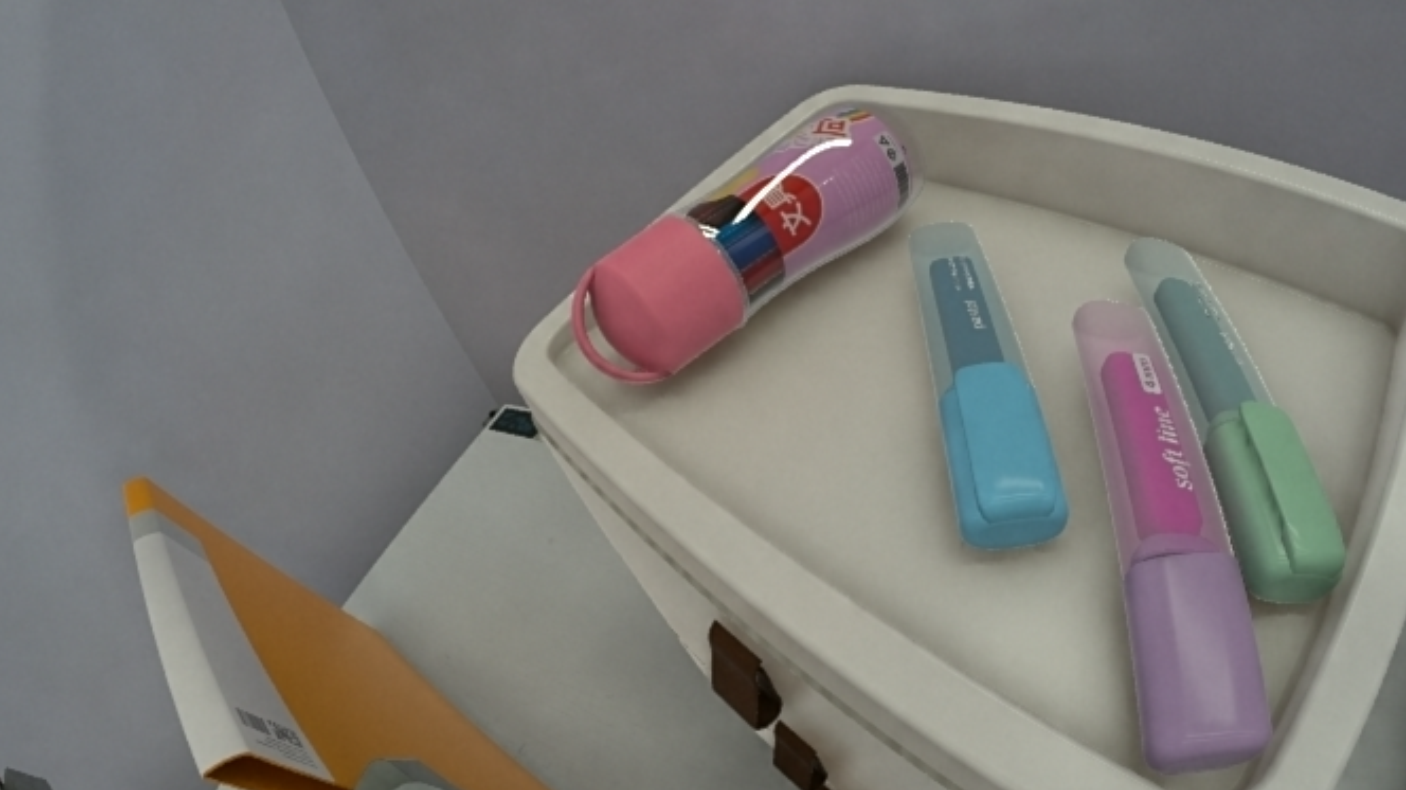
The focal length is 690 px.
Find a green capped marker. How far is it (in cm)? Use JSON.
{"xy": [1212, 378], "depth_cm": 13.8}
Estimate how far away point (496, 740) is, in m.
0.400
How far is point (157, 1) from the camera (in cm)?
31.4
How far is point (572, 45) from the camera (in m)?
0.359
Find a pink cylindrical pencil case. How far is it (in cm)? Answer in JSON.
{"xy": [786, 193], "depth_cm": 21.0}
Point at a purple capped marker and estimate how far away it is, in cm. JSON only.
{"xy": [1140, 378], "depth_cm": 14.6}
